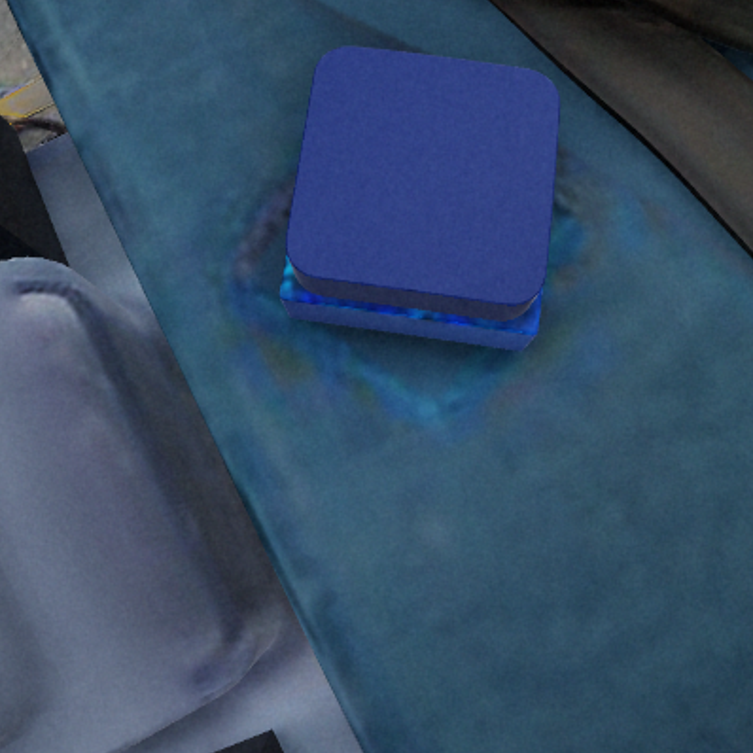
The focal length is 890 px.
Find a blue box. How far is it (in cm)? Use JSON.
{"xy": [396, 152], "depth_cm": 19.9}
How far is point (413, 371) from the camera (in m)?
0.234
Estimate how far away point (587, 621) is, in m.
0.220
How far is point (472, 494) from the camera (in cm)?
22.8
